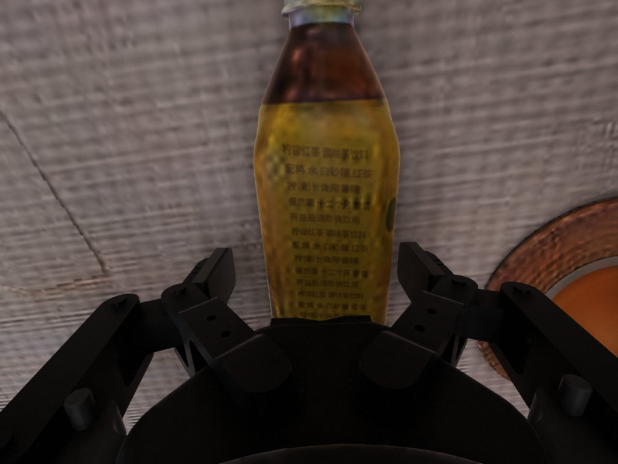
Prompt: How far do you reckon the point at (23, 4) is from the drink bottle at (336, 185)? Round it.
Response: Approx. 17 centimetres.

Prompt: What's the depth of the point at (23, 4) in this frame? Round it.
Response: Approx. 13 centimetres.

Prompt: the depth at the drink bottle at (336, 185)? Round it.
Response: Approx. 11 centimetres.

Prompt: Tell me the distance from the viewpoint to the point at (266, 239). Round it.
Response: Approx. 12 centimetres.

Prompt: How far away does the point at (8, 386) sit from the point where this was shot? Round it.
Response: Approx. 24 centimetres.

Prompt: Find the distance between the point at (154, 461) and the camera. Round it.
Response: Approx. 5 centimetres.

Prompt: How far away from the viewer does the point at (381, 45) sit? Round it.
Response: Approx. 14 centimetres.

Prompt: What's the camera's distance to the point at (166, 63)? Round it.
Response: Approx. 14 centimetres.

